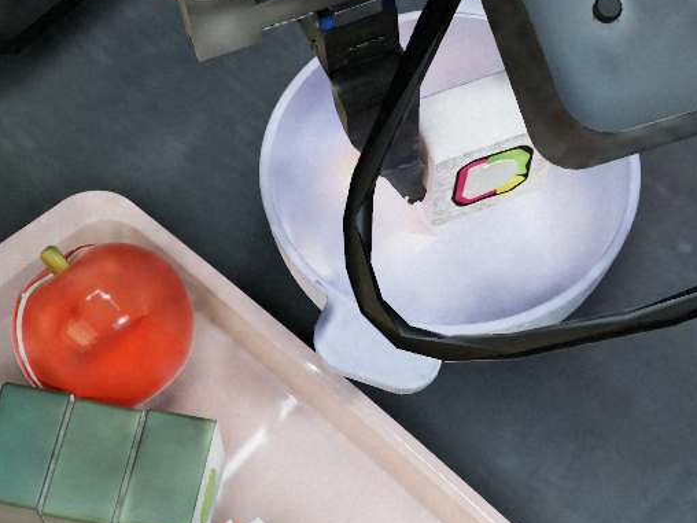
1. Depth to the red toy food near (84, 317), please. Round it.
17 inches
2. Along the viewing direction, how far away is the spot at pixel (284, 396)? Round it.
19 inches
3. How far is the spot at pixel (578, 456) beyond the spot at pixel (454, 153) as seen from the camera? Round it.
3 inches
4. What distance separates the spot at pixel (121, 335) from the spot at pixel (284, 396)? Round it.
3 inches
5. What's the distance to the spot at pixel (121, 335) from the camera position? Round it.
17 inches
6. In this picture, how far from the camera is the spot at pixel (581, 142)? Round it.
10 inches
7. The spot at pixel (574, 442) is how far from the camera? Round it.
19 inches
8. Measure the spot at pixel (574, 442) to the red toy food near (84, 317), straight line. Round it.
6 inches
